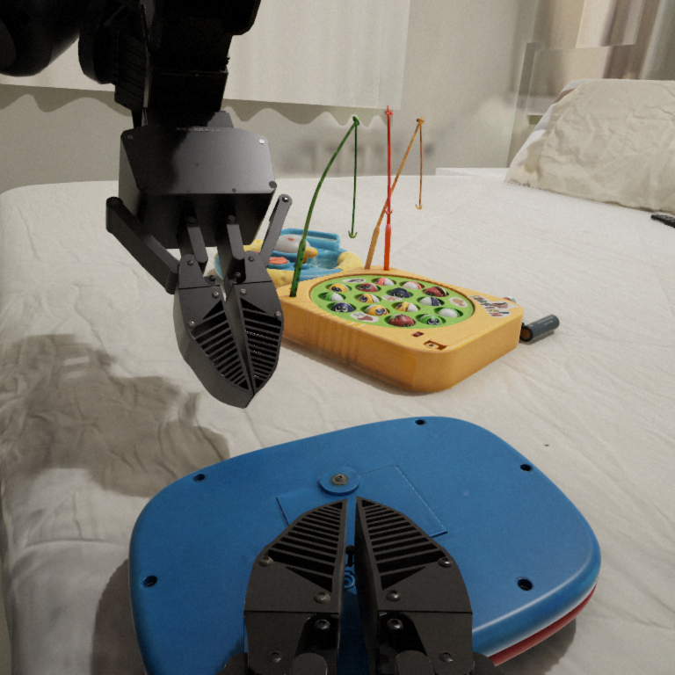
Query: how far is it the red fishing rod near (387, 262) to point (544, 261)
[millimeters] Return JSON.
Result: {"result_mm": 307}
Query: At what distance from the camera does the green fishing rod near (301, 248) appear? [millimeters] Return JSON.
Result: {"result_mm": 440}
Query: Report the point-to-point distance between point (664, 231) and the dark blue battery near (541, 324). [millimeters] Return JSON.
Result: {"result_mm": 688}
Query: Can you tell how far the red fishing rod near (387, 262) is from the camera? [millimeters] Return JSON.
Result: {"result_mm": 546}
Query: In three-dimensional space, how far apart are the green fishing rod near (301, 248) and point (393, 221)? [millimeters] Return JSON.
Result: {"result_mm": 536}
